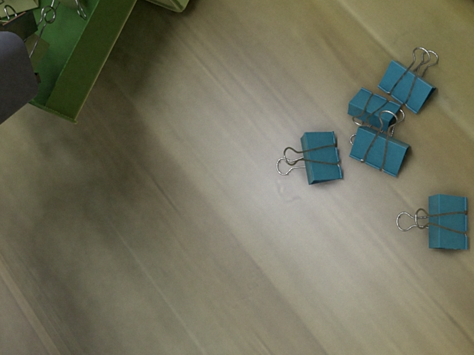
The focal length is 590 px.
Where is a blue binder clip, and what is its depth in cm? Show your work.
Pixel: (400, 80)
Opposite edges: (395, 100), (430, 50)
Size in the image = √((430 − 395)² + (100 − 50)²) = 61 px
True size ≈ 5.6 cm
Depth = focal length × true size ÷ size in the image = 590 × 5.6 ÷ 61 = 54.2 cm
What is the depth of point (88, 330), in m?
0.555
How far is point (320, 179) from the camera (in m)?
0.514
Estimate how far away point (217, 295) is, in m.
0.533
